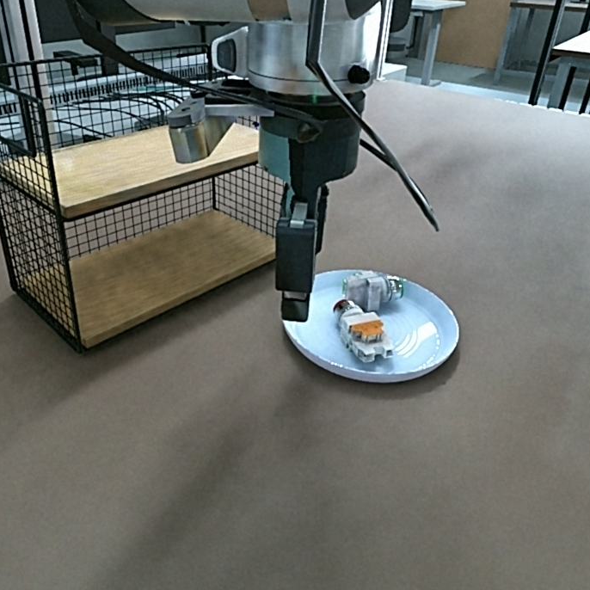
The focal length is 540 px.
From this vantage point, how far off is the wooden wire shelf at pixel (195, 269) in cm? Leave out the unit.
64.1
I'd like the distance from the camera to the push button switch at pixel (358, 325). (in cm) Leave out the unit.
54.5
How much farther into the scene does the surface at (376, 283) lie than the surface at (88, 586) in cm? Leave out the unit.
24.7
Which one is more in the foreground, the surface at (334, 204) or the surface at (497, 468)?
surface at (497, 468)
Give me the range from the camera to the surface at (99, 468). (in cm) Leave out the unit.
42.4
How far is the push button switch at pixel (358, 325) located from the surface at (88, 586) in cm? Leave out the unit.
31.7
